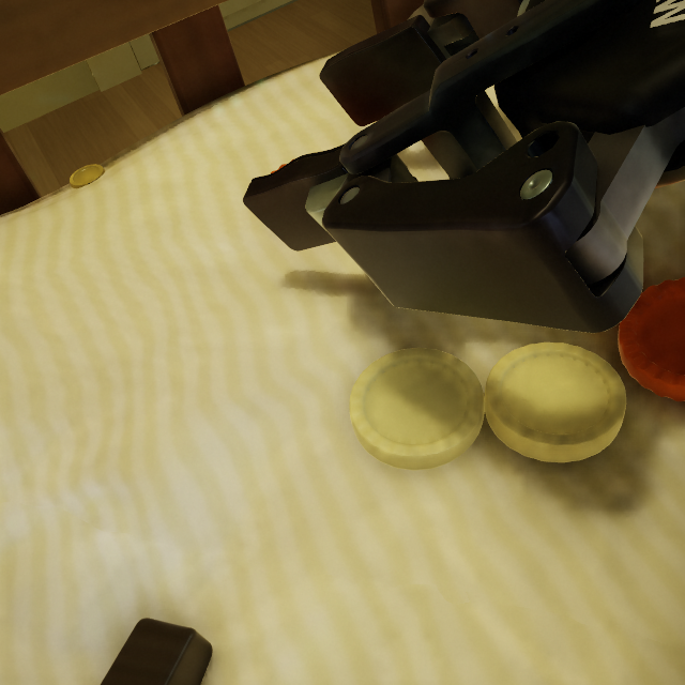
d(the yellow chip at pixel (x=553, y=422), the spot at pixel (x=294, y=384))	2.6 inches
distance camera to the yellow chip at pixel (x=553, y=422)	7.0 inches
the spot at pixel (x=485, y=102) vs the spot at pixel (x=274, y=355) farther	the spot at pixel (x=274, y=355)
camera range gap the spot at pixel (x=69, y=185) over the spot at pixel (x=294, y=384)	4.2 inches
distance from camera to the spot at pixel (x=139, y=239)	9.8 inches
